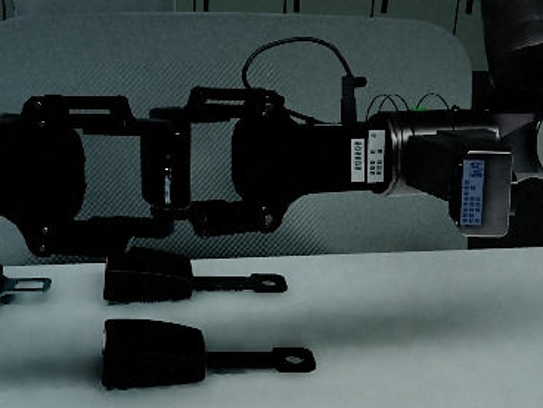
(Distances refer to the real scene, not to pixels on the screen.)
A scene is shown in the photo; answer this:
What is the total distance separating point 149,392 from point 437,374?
0.21 metres

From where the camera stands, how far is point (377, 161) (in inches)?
21.83

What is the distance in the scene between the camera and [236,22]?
0.84 m

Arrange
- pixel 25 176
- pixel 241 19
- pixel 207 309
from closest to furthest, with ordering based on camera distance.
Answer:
pixel 25 176, pixel 207 309, pixel 241 19

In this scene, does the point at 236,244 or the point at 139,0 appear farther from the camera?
the point at 139,0

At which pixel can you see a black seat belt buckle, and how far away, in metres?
(180, 359), 0.603 metres

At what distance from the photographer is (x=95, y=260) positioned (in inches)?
32.11

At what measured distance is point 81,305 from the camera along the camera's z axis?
0.71m

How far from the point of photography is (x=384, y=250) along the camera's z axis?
33.85 inches

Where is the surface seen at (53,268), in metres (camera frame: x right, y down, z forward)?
(-0.196, 0.058, 0.766)

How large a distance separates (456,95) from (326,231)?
0.18 meters

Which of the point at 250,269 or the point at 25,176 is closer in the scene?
the point at 25,176

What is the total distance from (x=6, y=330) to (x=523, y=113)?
0.42 metres

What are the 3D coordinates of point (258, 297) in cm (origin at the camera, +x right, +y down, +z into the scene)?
(-1.1, 8.0, 73.5)

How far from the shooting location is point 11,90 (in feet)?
2.57

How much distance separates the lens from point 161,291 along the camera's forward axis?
2.335 ft

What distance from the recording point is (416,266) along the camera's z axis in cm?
80.3

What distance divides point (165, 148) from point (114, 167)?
1.093ft
